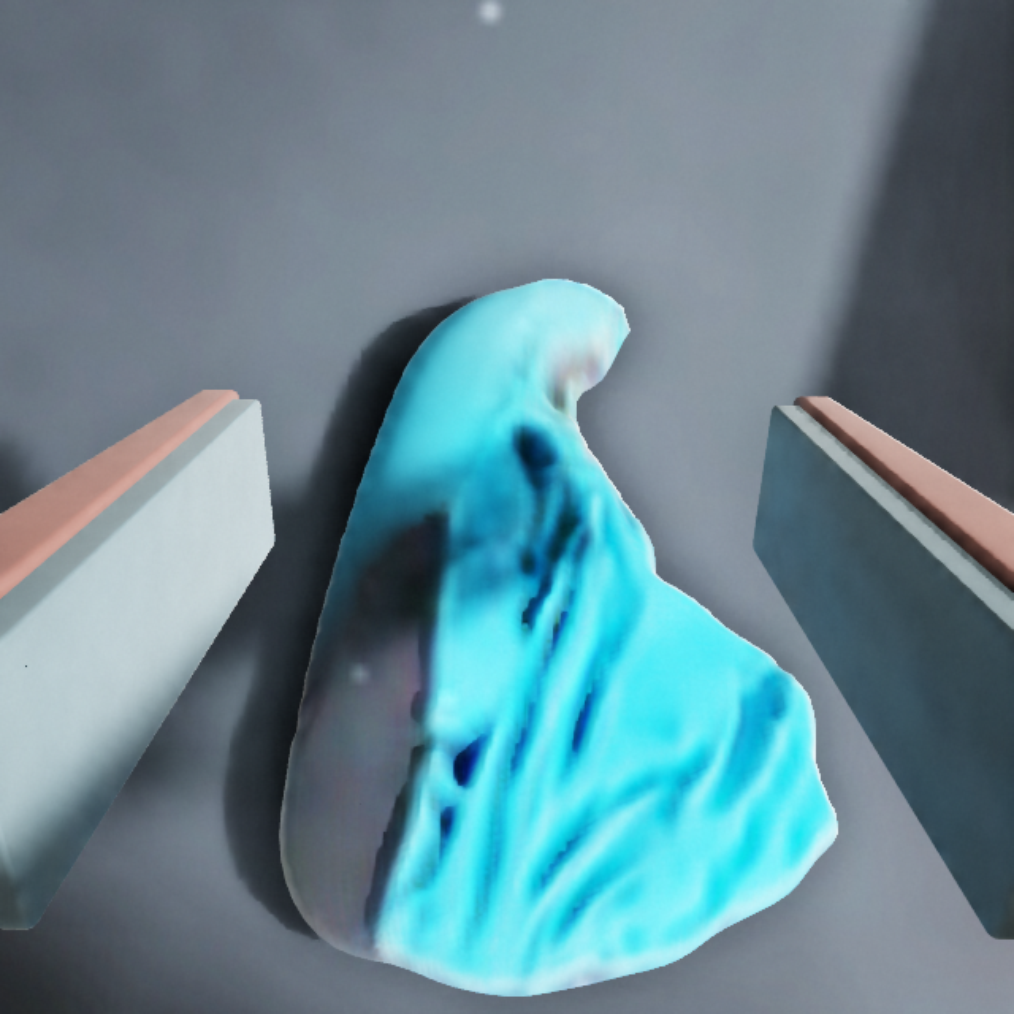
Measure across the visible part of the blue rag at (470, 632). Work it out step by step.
Physical size ≈ 9.6 cm
Endpoints: (377, 435), (633, 972)
Apparent size = √((633 − 377)² + (972 − 435)²) = 595 px
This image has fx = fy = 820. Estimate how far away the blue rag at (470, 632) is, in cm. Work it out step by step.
Depth = focal length × physical size / apparent size = 820 × 9.6 / 595 = 13.2 cm
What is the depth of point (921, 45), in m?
0.143
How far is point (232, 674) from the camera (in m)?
0.148
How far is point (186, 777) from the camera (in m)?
0.149
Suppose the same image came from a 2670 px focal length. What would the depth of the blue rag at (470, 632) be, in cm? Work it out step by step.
Depth = focal length × physical size / apparent size = 2670 × 9.6 / 595 = 43.1 cm
